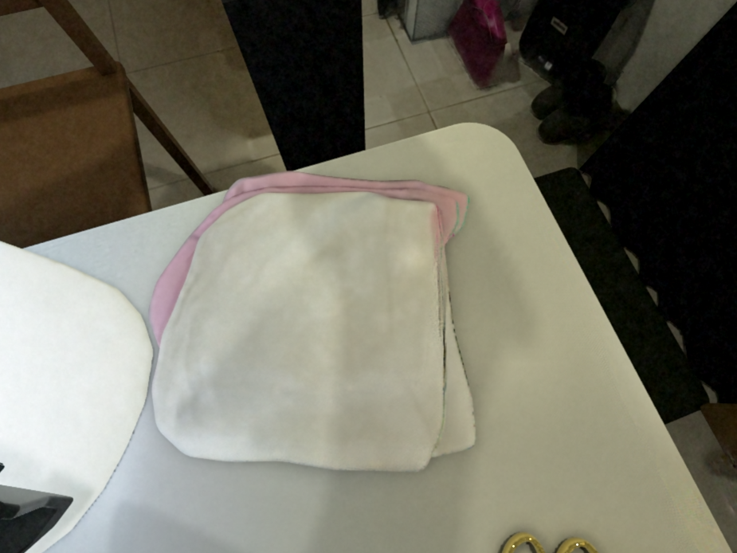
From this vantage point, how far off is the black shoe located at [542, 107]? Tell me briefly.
Close to 117.2cm.
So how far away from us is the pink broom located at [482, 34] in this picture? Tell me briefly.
Looks like 115.5cm.
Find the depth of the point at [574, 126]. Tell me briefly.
The camera is 113.1cm from the point at [574, 126].
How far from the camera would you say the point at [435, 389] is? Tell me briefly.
24.2cm from the camera.
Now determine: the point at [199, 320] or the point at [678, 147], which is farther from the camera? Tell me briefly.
I think the point at [678, 147].
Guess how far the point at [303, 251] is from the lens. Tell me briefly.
Around 26.3cm.
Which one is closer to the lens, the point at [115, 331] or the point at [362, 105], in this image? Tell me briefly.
The point at [115, 331] is closest.
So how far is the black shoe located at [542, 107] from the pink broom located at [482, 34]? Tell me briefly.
Close to 29.1cm.
